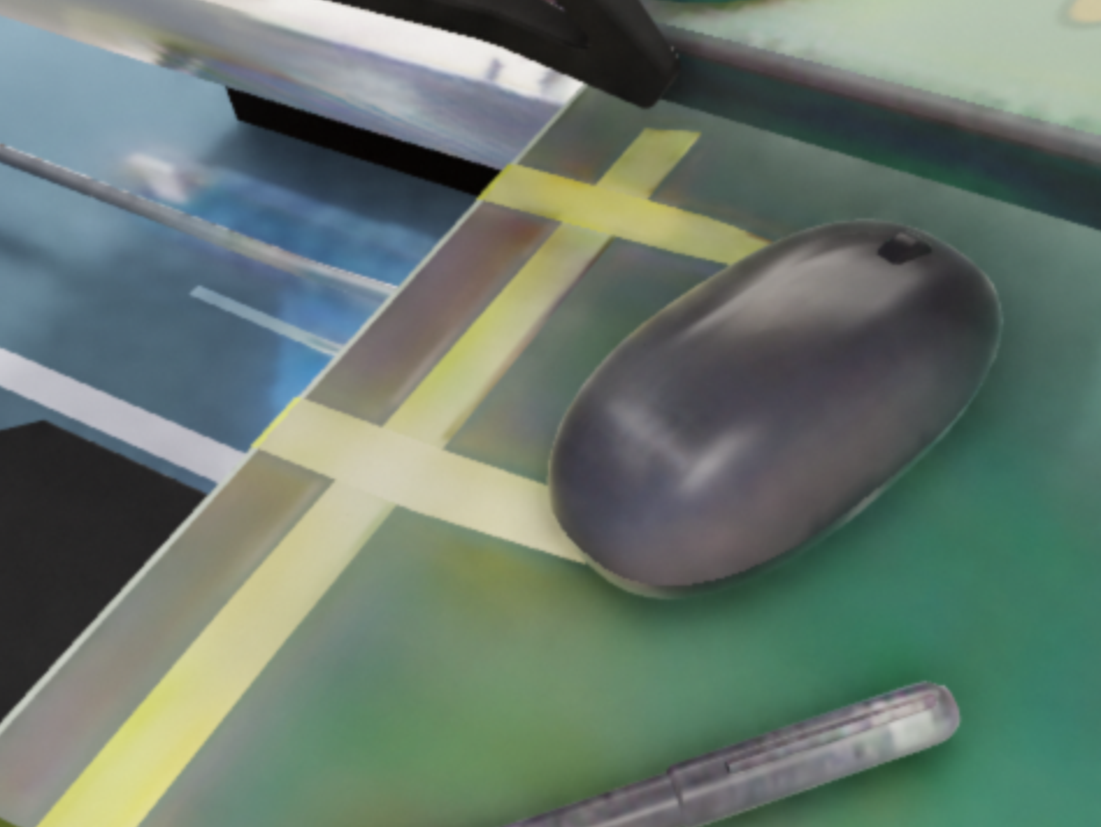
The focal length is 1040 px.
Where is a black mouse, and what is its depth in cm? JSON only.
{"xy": [702, 493], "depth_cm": 17.3}
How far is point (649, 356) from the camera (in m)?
0.18
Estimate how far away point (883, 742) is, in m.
0.17
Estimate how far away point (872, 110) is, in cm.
16.0
